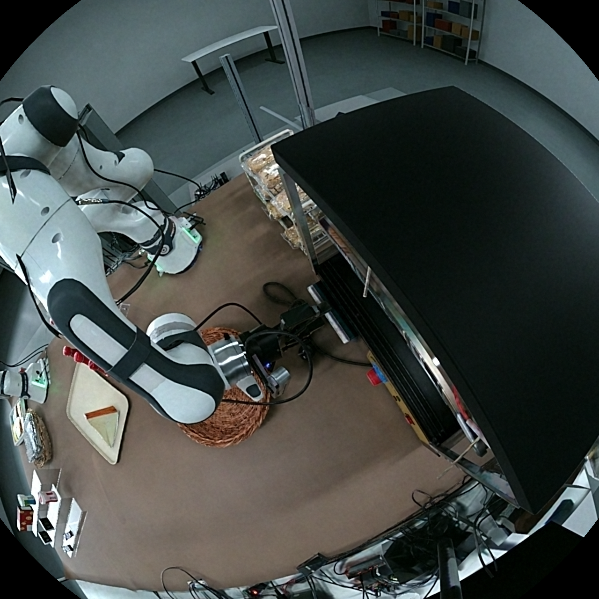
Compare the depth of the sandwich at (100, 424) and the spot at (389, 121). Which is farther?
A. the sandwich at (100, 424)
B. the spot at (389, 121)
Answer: A
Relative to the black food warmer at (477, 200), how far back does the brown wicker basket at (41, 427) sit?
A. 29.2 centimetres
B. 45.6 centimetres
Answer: B
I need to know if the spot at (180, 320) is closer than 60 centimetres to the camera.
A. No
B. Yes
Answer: B
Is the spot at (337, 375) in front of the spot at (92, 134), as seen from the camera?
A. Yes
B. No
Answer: A
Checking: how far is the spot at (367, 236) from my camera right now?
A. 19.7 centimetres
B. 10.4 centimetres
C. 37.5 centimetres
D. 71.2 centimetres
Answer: A
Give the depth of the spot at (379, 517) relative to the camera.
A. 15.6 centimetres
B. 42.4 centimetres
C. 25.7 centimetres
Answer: B
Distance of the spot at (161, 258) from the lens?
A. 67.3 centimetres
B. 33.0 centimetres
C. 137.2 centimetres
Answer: A
